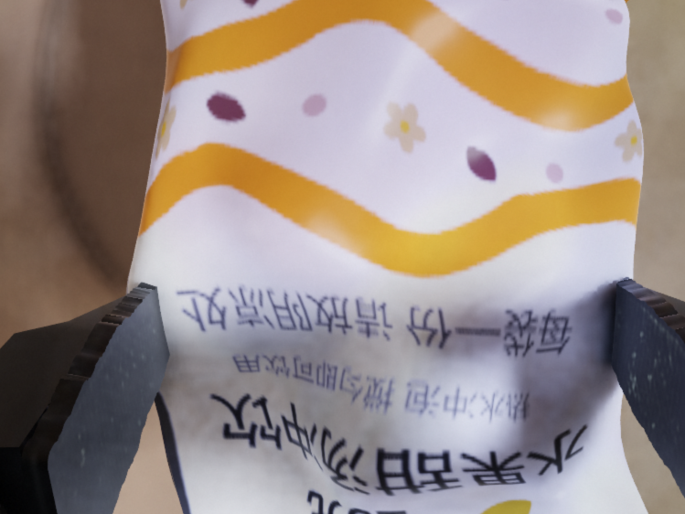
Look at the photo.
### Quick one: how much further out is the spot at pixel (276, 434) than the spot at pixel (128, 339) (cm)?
About 2.7 centimetres.

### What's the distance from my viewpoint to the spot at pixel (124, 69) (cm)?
About 25.2 centimetres.

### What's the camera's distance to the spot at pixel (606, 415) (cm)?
About 12.6 centimetres.

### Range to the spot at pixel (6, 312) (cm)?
About 21.7 centimetres.

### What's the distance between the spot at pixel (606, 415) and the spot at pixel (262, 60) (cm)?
About 8.2 centimetres.

